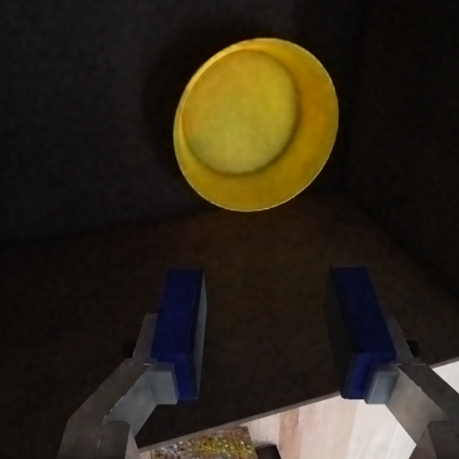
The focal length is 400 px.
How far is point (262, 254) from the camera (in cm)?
29.6
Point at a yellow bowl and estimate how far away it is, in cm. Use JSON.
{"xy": [266, 137], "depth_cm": 32.0}
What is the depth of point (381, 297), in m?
0.257
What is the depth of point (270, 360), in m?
0.219
